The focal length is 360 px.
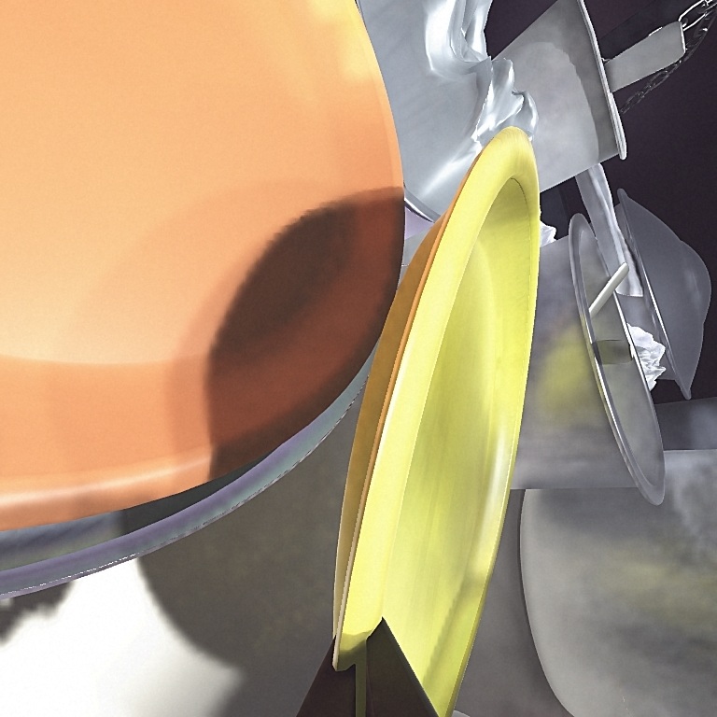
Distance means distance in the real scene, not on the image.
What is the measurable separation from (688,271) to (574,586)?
586 millimetres

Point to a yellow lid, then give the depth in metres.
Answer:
[404, 573], 0.117 metres

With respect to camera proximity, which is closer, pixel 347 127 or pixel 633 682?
pixel 347 127

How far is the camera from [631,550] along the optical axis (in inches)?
13.23

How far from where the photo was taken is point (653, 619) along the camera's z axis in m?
0.308

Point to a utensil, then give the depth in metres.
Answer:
[597, 301], 0.406 metres

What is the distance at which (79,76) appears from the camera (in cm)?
9.3

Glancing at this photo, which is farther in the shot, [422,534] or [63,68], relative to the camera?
[422,534]

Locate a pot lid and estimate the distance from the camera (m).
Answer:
(690,289), 0.612 m

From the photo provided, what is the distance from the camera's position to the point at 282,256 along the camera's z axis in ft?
0.447

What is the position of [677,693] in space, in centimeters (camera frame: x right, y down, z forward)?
(26.3, 27.6, 29.5)

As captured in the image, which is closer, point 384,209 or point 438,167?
point 384,209

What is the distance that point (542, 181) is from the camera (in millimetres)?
391

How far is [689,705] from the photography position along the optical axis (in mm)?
291

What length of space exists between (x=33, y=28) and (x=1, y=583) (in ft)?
0.418

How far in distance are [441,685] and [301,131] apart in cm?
25.7

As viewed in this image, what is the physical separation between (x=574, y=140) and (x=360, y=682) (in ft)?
1.437

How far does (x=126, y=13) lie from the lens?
0.104 m

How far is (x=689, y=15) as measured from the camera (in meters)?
0.449

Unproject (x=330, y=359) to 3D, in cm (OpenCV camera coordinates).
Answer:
(-1.0, 0.1, 12.9)
